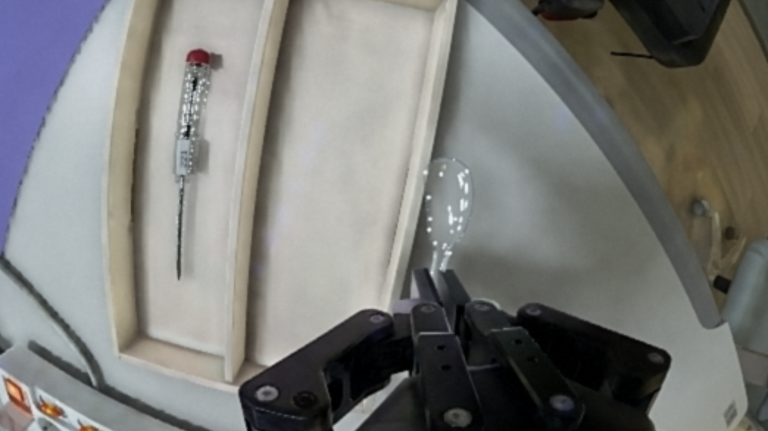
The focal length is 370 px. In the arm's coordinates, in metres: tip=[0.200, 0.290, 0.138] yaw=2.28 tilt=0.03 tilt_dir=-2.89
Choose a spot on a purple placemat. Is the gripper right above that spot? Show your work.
Purple placemat: pixel (8, 27)
Spot straight below the gripper: (413, 253)
Error right in the picture ~ -0.321 m
Error up in the picture ~ 0.185 m
Picture right, in the arm's axes = (cos(yaw), sin(yaw)) = (cos(2.28), sin(2.28)) = (-0.651, 0.759)
Picture up, in the arm's axes = (-sin(yaw), cos(yaw)) = (-0.759, -0.651)
Move = error right * picture right + error up * picture up = -0.321 * (-0.651, 0.759) + 0.185 * (-0.759, -0.651) = (0.069, -0.364) m
Target = tip + move = (0.200, 0.290) + (0.069, -0.364) = (0.269, -0.074) m
Distance to move = sqrt(0.069**2 + (-0.364)**2) = 0.370 m
Lined up (within 0.02 m)? 0.370 >= 0.02, so no
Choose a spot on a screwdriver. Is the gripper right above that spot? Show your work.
Screwdriver: pixel (190, 109)
Spot straight below the gripper: (413, 253)
Error right in the picture ~ -0.128 m
Error up in the picture ~ 0.089 m
Picture right, in the arm's axes = (cos(yaw), sin(yaw)) = (cos(2.28), sin(2.28)) = (-0.651, 0.759)
Picture up, in the arm's axes = (-sin(yaw), cos(yaw)) = (-0.759, -0.651)
Move = error right * picture right + error up * picture up = -0.128 * (-0.651, 0.759) + 0.089 * (-0.759, -0.651) = (0.016, -0.155) m
Target = tip + move = (0.200, 0.290) + (0.016, -0.155) = (0.216, 0.135) m
Distance to move = sqrt(0.016**2 + (-0.155)**2) = 0.156 m
Lined up (within 0.02 m)? 0.156 >= 0.02, so no
